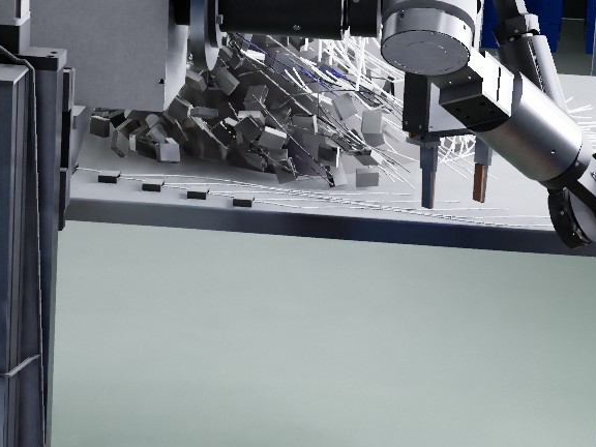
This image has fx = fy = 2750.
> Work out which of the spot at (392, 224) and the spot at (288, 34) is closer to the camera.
the spot at (288, 34)
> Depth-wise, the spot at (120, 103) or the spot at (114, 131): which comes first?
the spot at (120, 103)
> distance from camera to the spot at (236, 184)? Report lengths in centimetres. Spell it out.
three hundred fifty-eight centimetres
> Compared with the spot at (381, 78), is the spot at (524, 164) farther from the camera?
no
